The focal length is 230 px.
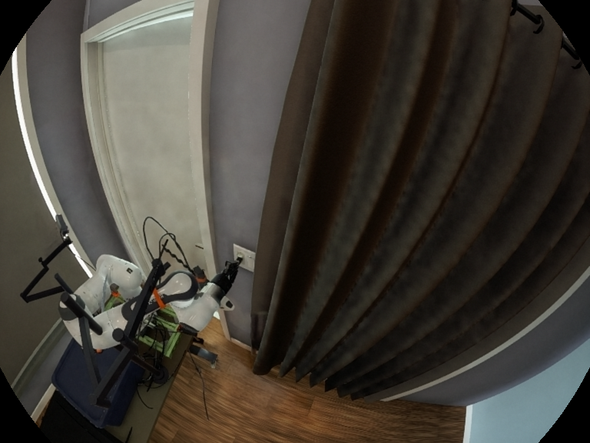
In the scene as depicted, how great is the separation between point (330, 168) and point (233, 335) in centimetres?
155.3

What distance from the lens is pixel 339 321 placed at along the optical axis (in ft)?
2.606

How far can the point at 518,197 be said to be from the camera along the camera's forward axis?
33.0 cm

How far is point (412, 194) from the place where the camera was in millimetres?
452

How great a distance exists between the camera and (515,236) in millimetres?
335

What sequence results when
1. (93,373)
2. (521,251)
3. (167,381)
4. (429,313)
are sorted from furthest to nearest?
(167,381), (429,313), (521,251), (93,373)

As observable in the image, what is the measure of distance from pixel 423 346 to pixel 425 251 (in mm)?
491

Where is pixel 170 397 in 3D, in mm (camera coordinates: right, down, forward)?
(-925, 1308, 1149)

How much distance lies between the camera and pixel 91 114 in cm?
75.9

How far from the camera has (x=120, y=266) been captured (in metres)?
0.711

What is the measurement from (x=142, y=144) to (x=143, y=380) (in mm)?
1161

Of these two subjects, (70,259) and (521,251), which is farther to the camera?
(70,259)

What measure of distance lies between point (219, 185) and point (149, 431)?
112.3 centimetres

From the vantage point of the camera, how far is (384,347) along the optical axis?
809 mm

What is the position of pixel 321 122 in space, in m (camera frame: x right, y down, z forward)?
(0.044, -0.163, 0.349)

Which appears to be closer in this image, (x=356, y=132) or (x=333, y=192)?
(x=356, y=132)

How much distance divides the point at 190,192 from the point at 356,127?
0.872 m

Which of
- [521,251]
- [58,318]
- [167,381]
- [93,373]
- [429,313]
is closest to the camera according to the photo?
[93,373]

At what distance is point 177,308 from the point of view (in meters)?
0.633

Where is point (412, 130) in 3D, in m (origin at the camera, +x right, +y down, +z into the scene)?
(0.218, -0.169, 0.359)

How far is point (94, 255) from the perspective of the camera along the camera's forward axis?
3.971ft

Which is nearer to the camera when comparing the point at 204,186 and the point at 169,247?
the point at 204,186

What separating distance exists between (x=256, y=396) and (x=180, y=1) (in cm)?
213.7
